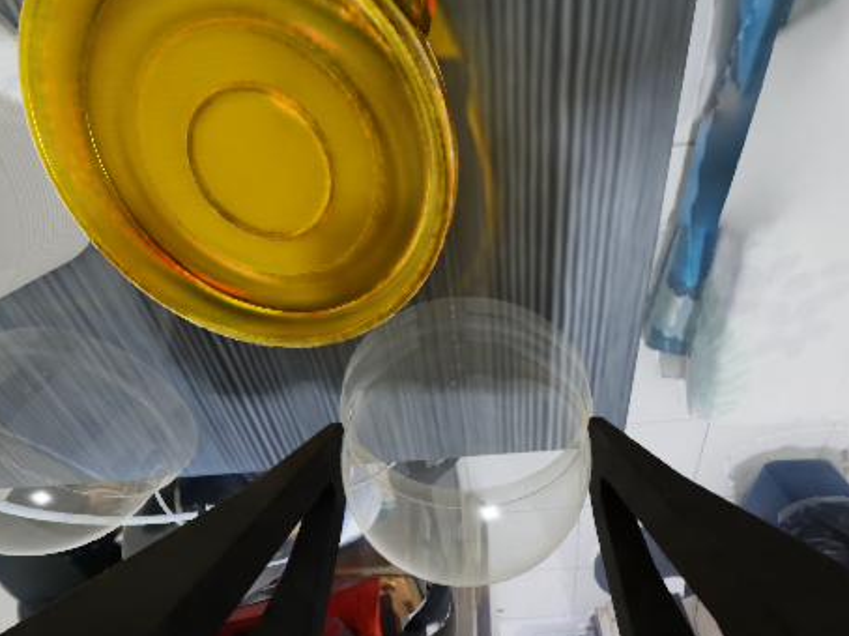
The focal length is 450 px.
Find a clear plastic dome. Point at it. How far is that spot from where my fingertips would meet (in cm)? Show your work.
Where the fingertips would meet: at (465, 439), depth ≈ 11.6 cm
Clear plastic dome: at (464, 457), depth ≈ 8.4 cm
Forward = object depth - fingertip depth = 8.4 - 11.6 = -3.2 cm
Right of the fingertips ≈ 0.0 cm
Down from the fingertips ≈ -0.1 cm
Total distance = √(forward² + right² + down²) = √((-3.2)² + 0.0² + (-0.1)²) = 3.2 cm
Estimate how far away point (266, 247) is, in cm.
8.4
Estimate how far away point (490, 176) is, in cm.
11.1
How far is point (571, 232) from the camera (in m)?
0.119
